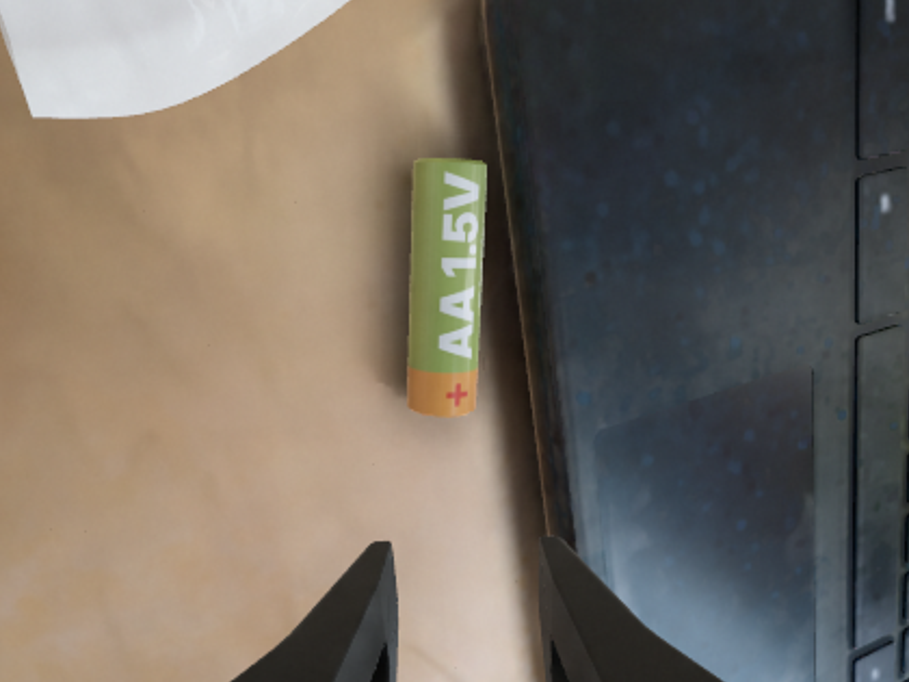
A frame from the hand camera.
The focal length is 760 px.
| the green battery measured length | 2.0 inches |
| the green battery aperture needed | 0.5 inches |
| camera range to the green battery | 5.7 inches |
